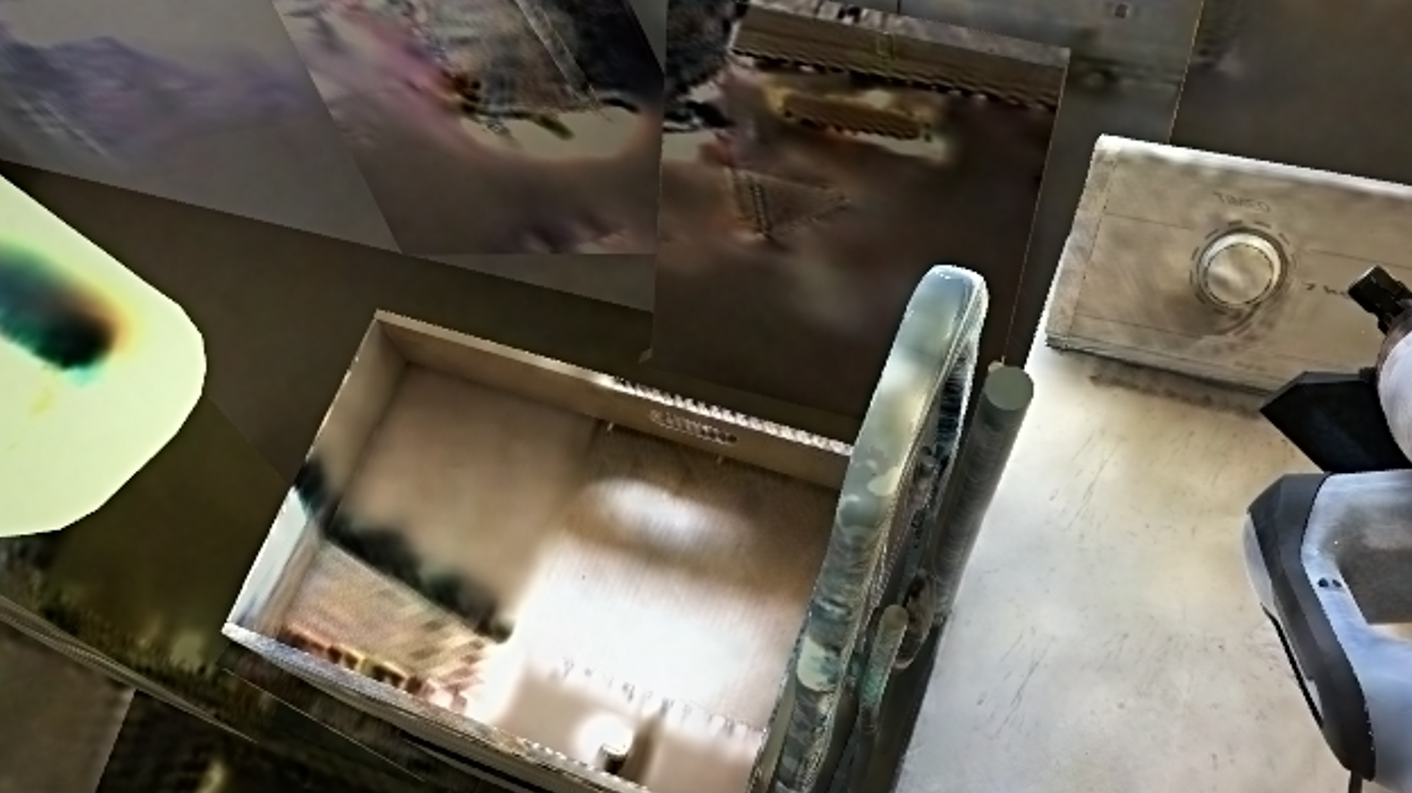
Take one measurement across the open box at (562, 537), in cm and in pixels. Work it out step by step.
True span ≈ 35.2 cm
Opposite edges: (482, 745), (624, 380)
Span in the image = √((624 − 482)² + (745 − 380)²) = 392 px
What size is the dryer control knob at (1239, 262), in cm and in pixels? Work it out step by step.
True span ≈ 6.0 cm
Opposite edges: (1239, 233), (1239, 307)
Span in the image = 307 − 233 = 74 px
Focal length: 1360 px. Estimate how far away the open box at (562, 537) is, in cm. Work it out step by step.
Depth = focal length × true span ÷ span in the image = 1360 × 35.2 ÷ 392 = 122.1 cm
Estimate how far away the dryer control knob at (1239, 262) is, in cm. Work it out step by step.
Depth = focal length × true span ÷ span in the image = 1360 × 6.0 ÷ 74 = 110.3 cm
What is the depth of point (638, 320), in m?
2.50
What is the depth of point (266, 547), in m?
1.27
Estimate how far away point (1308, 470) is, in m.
1.18
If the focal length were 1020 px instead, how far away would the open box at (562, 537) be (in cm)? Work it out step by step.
Depth = focal length × true span ÷ span in the image = 1020 × 35.2 ÷ 392 = 91.6 cm
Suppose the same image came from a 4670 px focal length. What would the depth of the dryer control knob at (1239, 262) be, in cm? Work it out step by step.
Depth = focal length × true span ÷ span in the image = 4670 × 6.0 ÷ 74 = 378.6 cm
